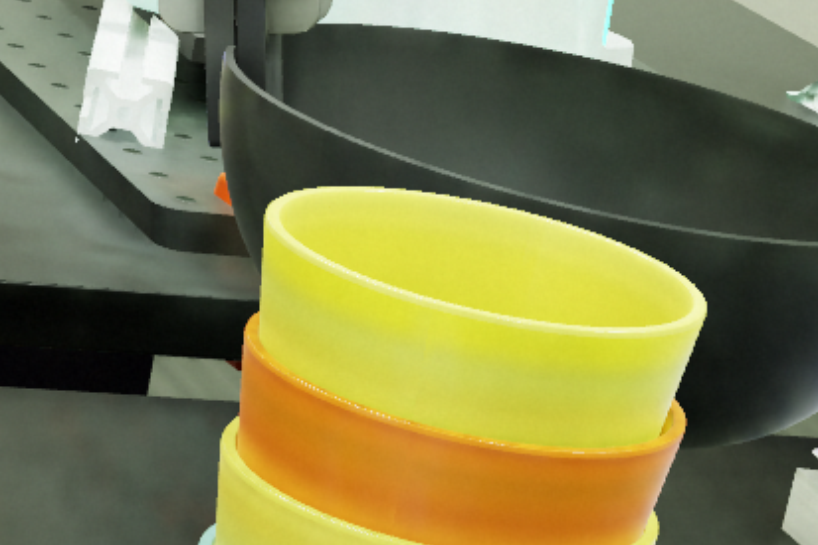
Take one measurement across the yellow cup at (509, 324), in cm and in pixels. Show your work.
True span ≈ 7.3 cm
Edges: (261, 270), (685, 364)
Span in the image = √((685 − 261)² + (364 − 270)²) = 434 px
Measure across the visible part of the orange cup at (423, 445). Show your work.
True span ≈ 7.3 cm
Edges: (239, 407), (659, 495)
Span in the image = √((659 − 239)² + (495 − 407)²) = 429 px
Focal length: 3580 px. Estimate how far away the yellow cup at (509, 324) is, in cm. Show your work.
Distance from the camera = focal length × true span ÷ span in the image = 3580 × 7.3 ÷ 434 = 60.2 cm
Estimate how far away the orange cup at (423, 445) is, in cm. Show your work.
Distance from the camera = focal length × true span ÷ span in the image = 3580 × 7.3 ÷ 429 = 60.9 cm
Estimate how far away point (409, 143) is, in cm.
89.8
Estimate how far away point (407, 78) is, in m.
0.897
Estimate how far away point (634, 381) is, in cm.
59.5
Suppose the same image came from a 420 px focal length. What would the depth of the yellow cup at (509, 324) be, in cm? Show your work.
Distance from the camera = focal length × true span ÷ span in the image = 420 × 7.3 ÷ 434 = 7.1 cm
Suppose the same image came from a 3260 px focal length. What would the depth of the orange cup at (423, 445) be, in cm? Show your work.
Distance from the camera = focal length × true span ÷ span in the image = 3260 × 7.3 ÷ 429 = 55.5 cm
